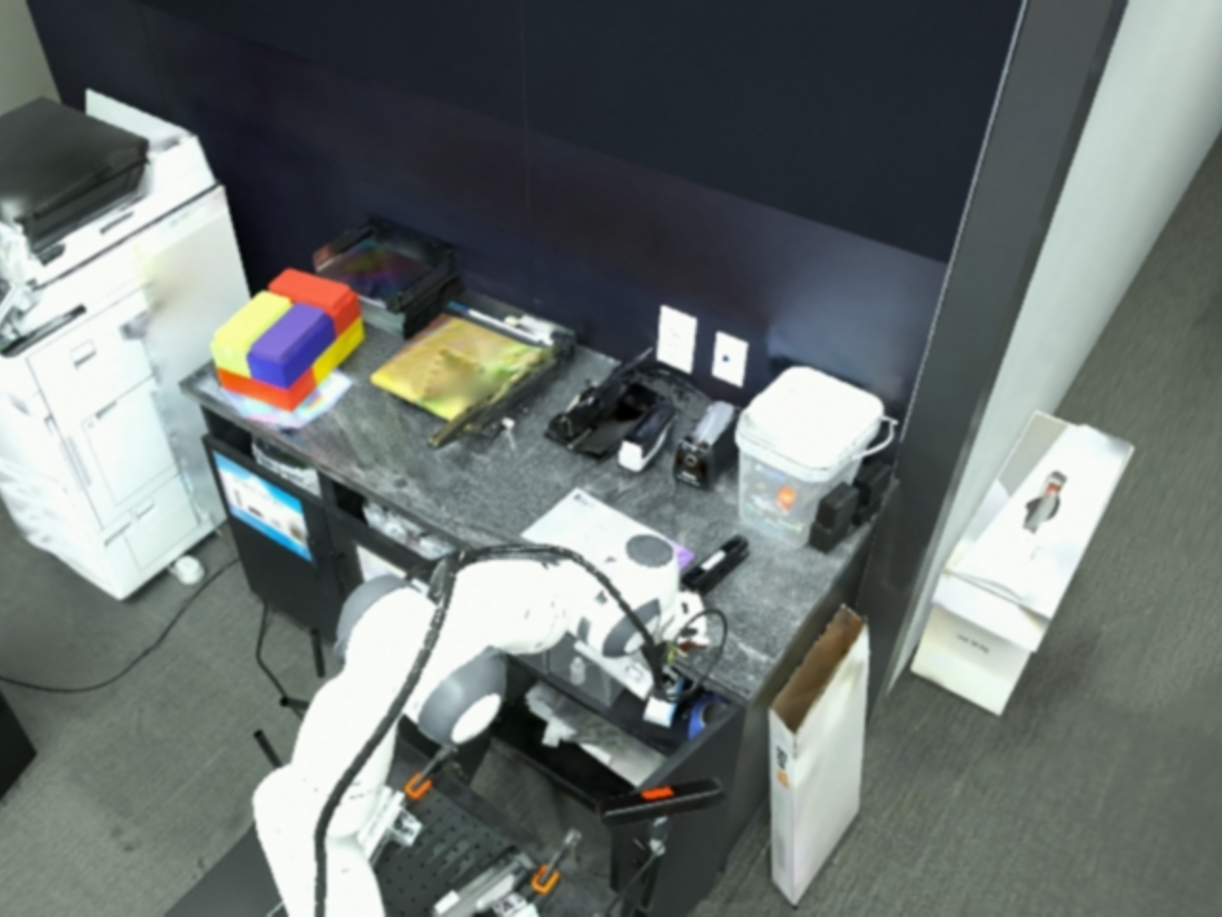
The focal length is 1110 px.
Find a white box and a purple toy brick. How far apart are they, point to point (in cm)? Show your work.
White box: at (1033, 570), depth ≈ 256.2 cm
Purple toy brick: at (300, 350), depth ≈ 235.8 cm
Offset across the image ≈ 173.1 cm
Depth offset = 256.2 − 235.8 = 20.4 cm
Straight-line distance = √(offset across the image² + depth offset²) = √(173.1² + 20.4²) = 174.3 cm
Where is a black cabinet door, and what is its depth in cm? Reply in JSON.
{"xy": [283, 537], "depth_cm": 268.0}
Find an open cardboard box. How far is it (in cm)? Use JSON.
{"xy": [808, 835], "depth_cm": 232.2}
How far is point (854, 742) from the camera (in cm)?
236.9
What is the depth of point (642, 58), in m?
1.97
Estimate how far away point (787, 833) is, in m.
2.27
